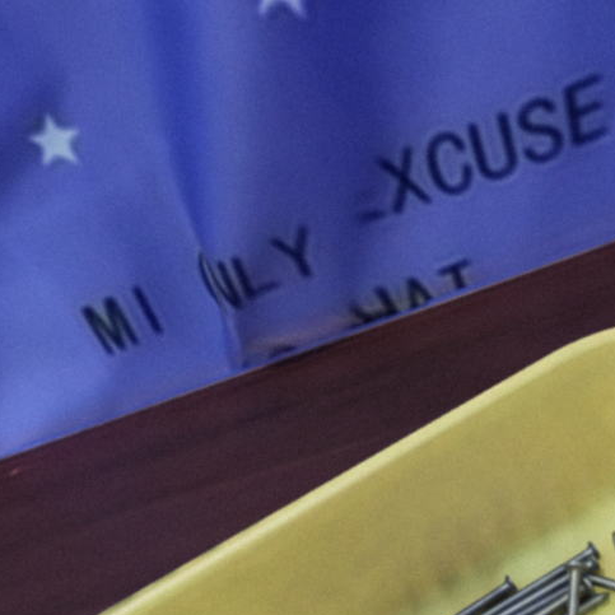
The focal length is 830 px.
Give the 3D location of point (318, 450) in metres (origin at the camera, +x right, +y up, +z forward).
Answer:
(0.005, -0.060, 0.345)

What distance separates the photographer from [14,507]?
393 mm

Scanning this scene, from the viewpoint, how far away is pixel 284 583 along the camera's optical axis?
23.4 cm

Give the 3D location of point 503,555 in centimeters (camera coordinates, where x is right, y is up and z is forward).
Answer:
(6.3, -7.9, 25.3)

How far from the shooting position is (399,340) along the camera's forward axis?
0.383 meters

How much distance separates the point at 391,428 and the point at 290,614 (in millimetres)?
116

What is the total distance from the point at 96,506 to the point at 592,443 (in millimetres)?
226

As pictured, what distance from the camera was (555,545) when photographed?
10.09 inches

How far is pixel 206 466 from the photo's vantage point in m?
0.364

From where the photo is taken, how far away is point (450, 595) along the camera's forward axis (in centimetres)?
25.2

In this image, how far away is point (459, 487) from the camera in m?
0.240

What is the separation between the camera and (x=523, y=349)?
346 millimetres

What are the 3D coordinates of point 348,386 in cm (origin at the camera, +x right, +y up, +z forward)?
(1.8, -3.6, 37.1)

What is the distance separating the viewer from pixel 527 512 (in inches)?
9.86
